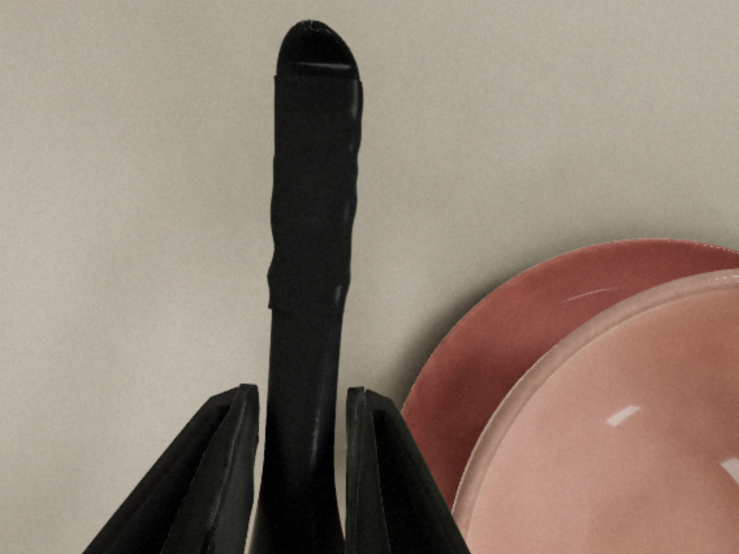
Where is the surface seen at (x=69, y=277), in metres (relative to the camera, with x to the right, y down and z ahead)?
(-0.099, 0.000, 0.221)

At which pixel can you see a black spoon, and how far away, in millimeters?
[305, 315], 118 millimeters

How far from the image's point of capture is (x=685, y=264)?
214 mm

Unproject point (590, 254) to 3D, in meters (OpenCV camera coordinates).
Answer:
(0.067, -0.007, 0.207)

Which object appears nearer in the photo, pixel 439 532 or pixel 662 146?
pixel 439 532

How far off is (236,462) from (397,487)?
2.4cm

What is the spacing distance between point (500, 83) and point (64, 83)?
0.150 m

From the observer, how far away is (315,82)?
0.136 metres

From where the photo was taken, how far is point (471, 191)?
0.230 metres

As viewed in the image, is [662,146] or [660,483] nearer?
[660,483]

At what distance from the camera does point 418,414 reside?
0.670 feet

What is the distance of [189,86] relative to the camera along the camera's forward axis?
230 millimetres

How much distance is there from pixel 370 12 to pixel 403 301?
0.336ft

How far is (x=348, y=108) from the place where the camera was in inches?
5.38

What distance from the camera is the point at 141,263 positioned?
222 mm

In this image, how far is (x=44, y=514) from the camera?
211 mm

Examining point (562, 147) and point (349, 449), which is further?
point (562, 147)

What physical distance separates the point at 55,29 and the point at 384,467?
0.669 ft
